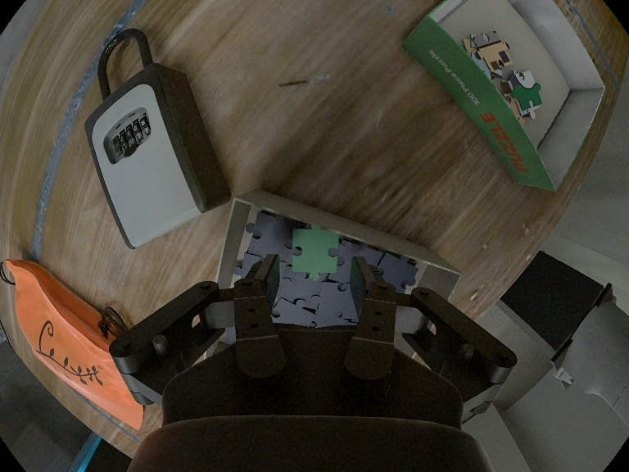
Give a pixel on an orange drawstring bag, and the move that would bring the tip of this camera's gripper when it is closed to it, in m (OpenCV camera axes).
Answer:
(78,360), offset (-0.308, 0.140, 0.051)

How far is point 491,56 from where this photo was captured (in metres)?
0.136

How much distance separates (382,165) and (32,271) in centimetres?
44.1

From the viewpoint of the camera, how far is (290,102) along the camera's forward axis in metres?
0.168

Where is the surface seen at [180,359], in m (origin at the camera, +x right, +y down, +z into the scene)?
(-0.045, 0.041, 0.071)

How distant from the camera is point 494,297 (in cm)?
21.4

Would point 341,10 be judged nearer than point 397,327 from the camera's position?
No

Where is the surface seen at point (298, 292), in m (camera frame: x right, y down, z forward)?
(-0.012, 0.044, 0.196)

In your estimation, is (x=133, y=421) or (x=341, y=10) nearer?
(x=341, y=10)

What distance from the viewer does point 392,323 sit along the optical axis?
77 millimetres

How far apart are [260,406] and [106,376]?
1.129 ft

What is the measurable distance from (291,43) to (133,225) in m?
0.177

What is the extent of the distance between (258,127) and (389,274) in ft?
0.482

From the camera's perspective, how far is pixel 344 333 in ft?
0.266

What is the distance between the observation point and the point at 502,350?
0.204ft

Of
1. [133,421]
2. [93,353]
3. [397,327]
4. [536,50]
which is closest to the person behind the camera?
[397,327]

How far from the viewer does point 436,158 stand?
17.8cm

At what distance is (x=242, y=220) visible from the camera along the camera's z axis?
172mm
